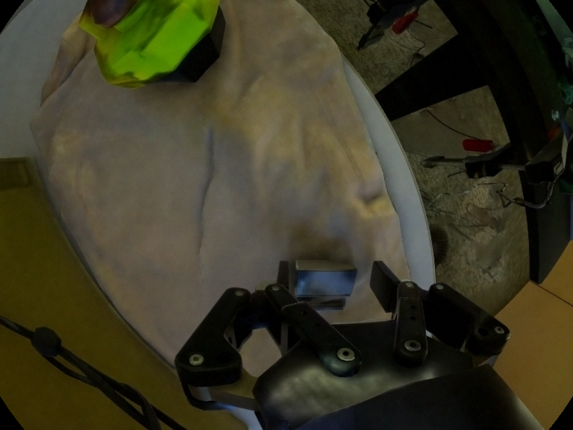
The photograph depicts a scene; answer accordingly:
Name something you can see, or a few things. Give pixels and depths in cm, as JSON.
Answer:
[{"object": "metal bracket", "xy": [340, 275], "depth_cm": 15.7}]

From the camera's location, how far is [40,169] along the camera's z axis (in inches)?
6.40

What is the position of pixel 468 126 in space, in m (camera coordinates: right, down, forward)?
(0.883, -0.428, 0.832)

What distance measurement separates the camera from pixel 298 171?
158 mm

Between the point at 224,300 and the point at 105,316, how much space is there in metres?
0.189

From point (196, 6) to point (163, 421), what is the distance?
0.215m

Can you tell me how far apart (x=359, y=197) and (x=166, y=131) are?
15.3cm

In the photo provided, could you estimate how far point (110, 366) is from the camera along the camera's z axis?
0.144m

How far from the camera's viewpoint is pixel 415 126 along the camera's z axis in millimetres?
837

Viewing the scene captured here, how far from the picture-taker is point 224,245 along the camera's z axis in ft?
0.555

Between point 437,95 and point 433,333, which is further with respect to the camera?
point 437,95

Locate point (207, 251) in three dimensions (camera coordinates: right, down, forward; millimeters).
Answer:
(-61, 28, 171)

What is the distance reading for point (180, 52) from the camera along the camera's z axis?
105mm

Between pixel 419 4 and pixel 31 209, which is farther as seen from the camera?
pixel 419 4

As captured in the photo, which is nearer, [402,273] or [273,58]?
[273,58]

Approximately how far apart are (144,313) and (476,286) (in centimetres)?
152.1

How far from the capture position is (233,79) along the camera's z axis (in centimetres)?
14.6

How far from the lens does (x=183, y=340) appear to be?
19.0 centimetres
